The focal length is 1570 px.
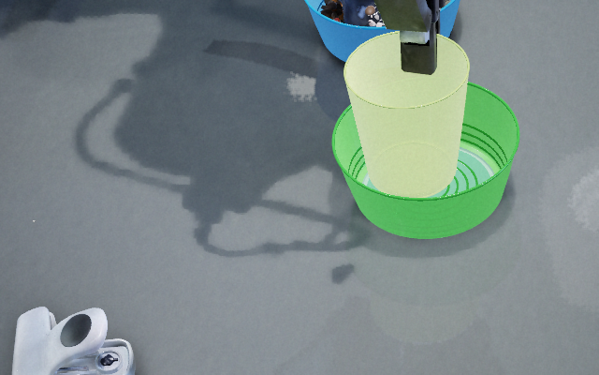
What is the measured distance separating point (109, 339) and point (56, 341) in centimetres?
3.8

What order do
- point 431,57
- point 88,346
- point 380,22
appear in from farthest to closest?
point 380,22
point 431,57
point 88,346

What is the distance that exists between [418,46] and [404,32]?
0.020 meters

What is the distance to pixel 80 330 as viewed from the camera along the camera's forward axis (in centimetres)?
90.7

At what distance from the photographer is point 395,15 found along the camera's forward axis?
0.927m

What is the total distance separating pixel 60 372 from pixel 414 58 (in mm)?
290

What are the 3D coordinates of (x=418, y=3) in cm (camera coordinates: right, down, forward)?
(6.9, -10.6, 90.8)

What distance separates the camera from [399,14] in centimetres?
92.4

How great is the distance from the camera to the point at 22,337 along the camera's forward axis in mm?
942

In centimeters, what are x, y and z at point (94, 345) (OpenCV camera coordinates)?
(-11.7, 9.0, 90.0)

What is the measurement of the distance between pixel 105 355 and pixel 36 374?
0.142ft

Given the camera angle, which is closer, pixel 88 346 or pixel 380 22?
pixel 88 346

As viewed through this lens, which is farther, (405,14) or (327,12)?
(327,12)

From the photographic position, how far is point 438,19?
97.5 centimetres

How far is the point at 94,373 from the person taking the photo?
0.929 metres

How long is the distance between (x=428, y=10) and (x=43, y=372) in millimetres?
311

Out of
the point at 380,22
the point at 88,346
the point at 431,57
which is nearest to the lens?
the point at 88,346

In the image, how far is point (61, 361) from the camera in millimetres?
906

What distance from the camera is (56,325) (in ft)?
3.044

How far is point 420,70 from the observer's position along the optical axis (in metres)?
0.985

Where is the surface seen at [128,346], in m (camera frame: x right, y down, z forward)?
(-0.102, 0.095, 0.937)

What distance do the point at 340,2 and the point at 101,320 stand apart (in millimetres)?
364

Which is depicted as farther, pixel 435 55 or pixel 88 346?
pixel 435 55
